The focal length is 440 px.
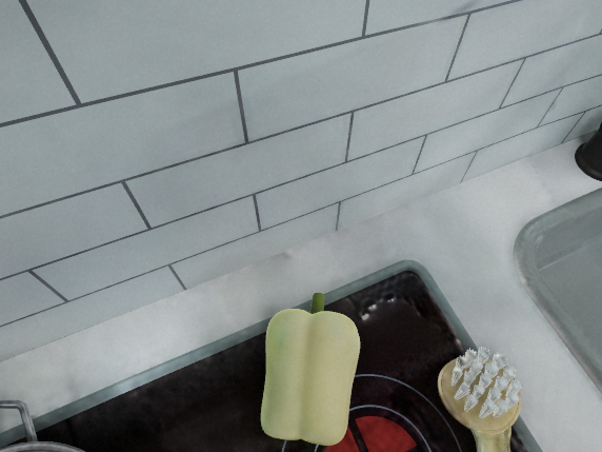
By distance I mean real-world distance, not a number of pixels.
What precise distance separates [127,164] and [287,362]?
10.8 centimetres

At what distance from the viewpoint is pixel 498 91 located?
22.5cm

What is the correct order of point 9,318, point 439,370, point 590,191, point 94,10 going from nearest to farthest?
point 94,10, point 9,318, point 439,370, point 590,191

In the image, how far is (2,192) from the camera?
152mm

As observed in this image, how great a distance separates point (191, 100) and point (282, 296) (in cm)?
14.3

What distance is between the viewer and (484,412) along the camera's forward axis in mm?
205

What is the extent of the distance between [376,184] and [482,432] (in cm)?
13.7

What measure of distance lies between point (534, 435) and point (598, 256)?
0.637ft

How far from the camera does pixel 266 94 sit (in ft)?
0.530

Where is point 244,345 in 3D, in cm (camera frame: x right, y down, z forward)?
(-3.0, 6.4, 24.5)

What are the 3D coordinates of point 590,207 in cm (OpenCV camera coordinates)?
(20.3, -1.3, 29.0)

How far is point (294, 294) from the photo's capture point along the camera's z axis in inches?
10.37

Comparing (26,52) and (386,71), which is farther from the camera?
(386,71)

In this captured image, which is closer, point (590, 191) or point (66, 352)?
point (66, 352)

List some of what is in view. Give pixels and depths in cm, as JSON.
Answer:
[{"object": "yellow bell pepper", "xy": [296, 394], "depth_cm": 19.6}, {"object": "yellow brush", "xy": [478, 388], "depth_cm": 20.7}]

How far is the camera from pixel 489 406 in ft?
0.660

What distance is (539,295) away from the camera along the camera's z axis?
0.845 ft

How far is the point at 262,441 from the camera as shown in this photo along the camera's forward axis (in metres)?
0.222
